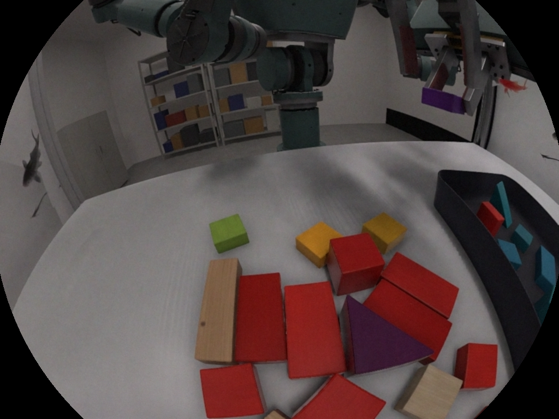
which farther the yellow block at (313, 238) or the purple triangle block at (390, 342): yellow block
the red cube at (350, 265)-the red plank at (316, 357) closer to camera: red plank
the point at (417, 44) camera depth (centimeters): 12.7
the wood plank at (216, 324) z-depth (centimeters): 9.8
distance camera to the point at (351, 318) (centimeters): 8.1
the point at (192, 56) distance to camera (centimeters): 13.2
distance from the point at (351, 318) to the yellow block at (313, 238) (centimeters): 7.5
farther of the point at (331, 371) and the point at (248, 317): point at (248, 317)
